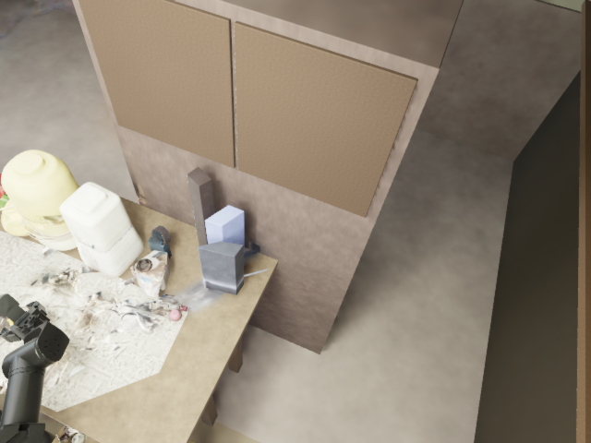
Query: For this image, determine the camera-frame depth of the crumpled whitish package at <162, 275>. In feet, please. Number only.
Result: 4.7
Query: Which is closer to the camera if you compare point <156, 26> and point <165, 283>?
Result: point <156, 26>
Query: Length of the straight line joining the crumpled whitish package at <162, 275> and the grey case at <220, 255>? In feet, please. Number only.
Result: 0.9
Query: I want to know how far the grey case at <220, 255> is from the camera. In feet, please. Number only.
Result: 4.2
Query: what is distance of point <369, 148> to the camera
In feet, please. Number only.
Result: 3.3
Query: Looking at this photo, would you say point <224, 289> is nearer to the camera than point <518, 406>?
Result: Yes
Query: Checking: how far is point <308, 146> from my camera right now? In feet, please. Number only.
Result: 3.5
